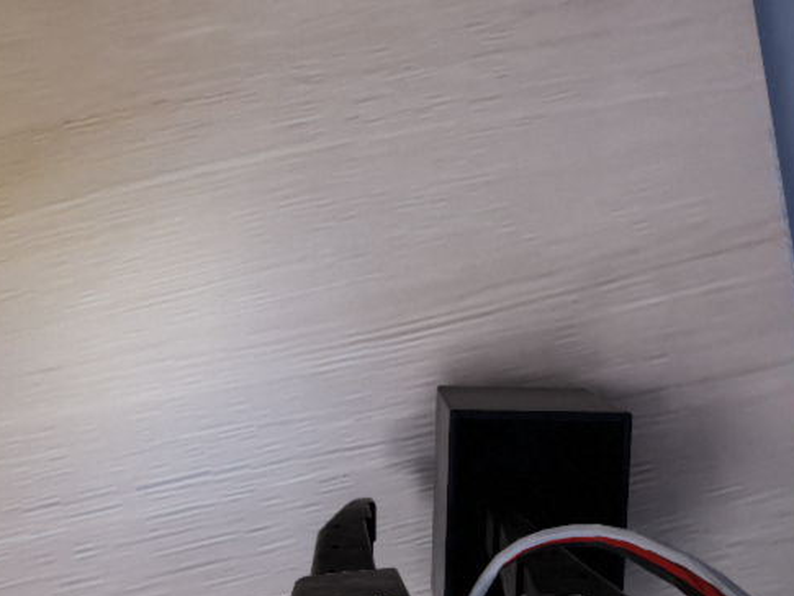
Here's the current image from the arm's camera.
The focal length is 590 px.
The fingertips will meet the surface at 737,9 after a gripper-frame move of 4.1 in right, 5.8 in up and 2.0 in forward.
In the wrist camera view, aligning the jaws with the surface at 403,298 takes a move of 0.2 in left and 2.1 in up.
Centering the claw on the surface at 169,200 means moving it 3.1 in left and 3.4 in up.
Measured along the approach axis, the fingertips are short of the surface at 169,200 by 1.5 in.
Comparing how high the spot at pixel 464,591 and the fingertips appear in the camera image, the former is lower.
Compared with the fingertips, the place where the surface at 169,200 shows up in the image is higher.
